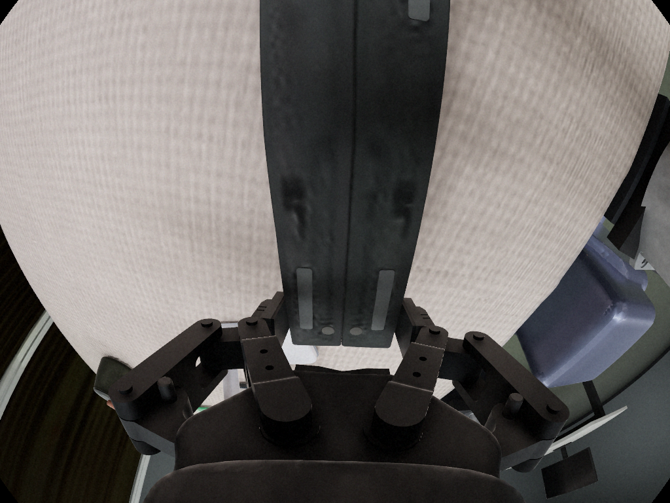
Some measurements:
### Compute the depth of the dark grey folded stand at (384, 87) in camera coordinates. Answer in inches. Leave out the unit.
3.1

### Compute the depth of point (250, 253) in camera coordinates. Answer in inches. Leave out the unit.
7.9

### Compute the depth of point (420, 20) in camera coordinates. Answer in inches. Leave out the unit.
2.5

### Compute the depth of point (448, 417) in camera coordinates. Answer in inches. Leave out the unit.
2.4

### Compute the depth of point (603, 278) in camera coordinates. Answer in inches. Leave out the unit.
10.2

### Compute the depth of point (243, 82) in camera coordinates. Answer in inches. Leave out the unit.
5.0

